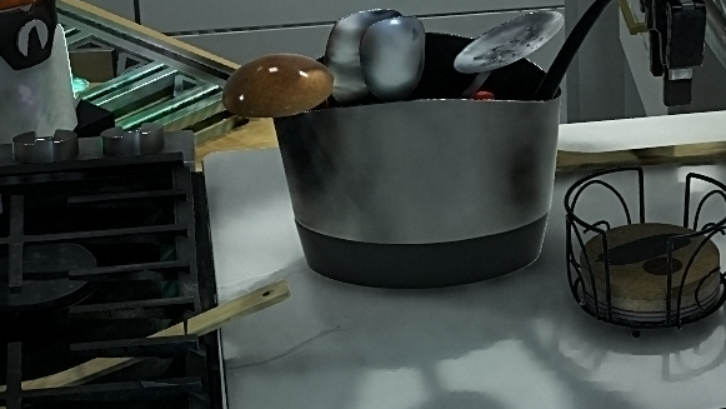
The brown wooden ladle @ 308,89 lies at a distance from the wooden cooking spoon @ 577,159 of about 0.4 metres.
The range from the camera to the wooden cooking spoon @ 577,159 is 2.7 metres.
In this image, the depth of the brown wooden ladle @ 308,89 is roughly 2.4 metres.
The depth of point 655,103 exceeds that of the round wire holder @ 570,213 by 1.4 metres.
As far as I can tell, point 329,364 is 2.4 metres from the camera.
The distance between the lens and point 401,156 is 2.5 metres.
The 3D distance between the round wire holder @ 570,213 and point 655,103 comes to 1.4 metres.
The picture puts point 94,184 at a depth of 2.7 metres.
